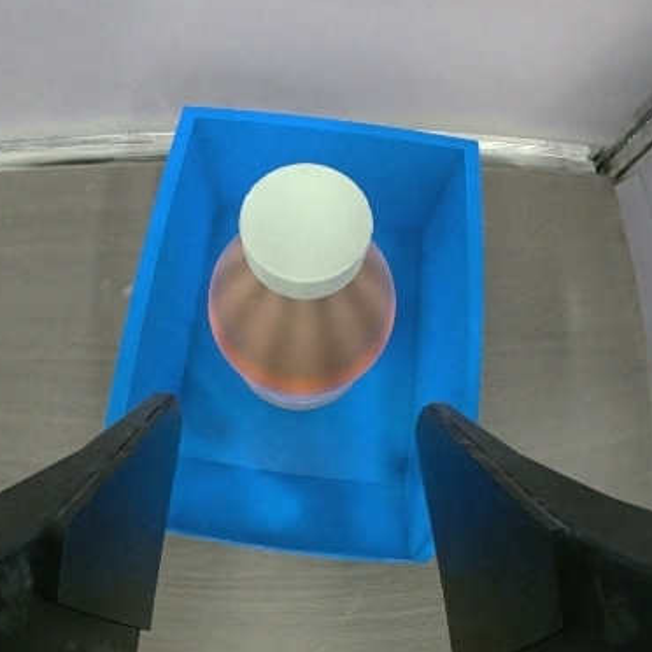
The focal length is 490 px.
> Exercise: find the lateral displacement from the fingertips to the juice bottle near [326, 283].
About 0.3 inches right.
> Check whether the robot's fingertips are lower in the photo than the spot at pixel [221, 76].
Yes.
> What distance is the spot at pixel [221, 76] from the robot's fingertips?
The fingertips are 11.5 inches from the spot at pixel [221, 76].
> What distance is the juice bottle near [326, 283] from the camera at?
Maybe 5.1 inches.
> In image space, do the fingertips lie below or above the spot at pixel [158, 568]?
In the frame, the fingertips are above the spot at pixel [158, 568].
